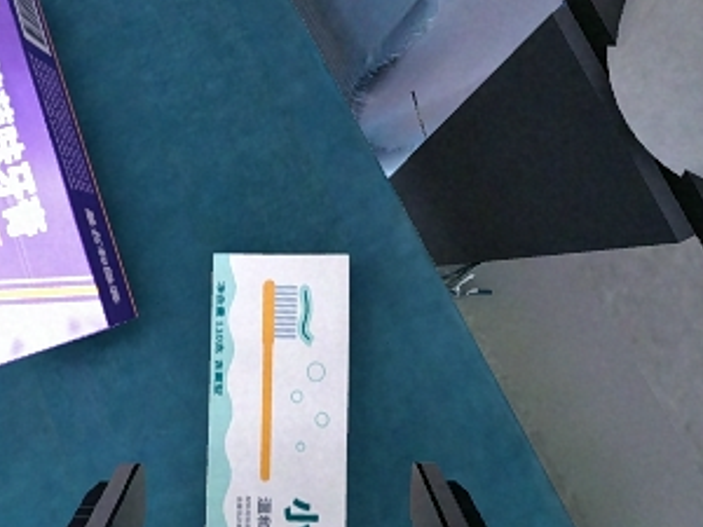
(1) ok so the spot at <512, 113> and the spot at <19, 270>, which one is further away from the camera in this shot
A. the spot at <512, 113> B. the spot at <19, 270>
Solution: A
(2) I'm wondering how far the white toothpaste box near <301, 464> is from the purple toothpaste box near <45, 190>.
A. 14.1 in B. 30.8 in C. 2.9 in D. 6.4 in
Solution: D
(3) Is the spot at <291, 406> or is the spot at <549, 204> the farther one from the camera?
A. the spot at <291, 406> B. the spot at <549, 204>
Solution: B
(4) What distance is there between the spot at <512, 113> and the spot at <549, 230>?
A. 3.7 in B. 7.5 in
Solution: A
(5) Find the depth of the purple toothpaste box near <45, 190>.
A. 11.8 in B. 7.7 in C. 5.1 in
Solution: B
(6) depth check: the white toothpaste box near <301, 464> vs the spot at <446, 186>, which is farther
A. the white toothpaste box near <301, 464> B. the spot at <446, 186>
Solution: B
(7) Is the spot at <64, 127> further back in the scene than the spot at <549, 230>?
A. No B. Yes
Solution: A
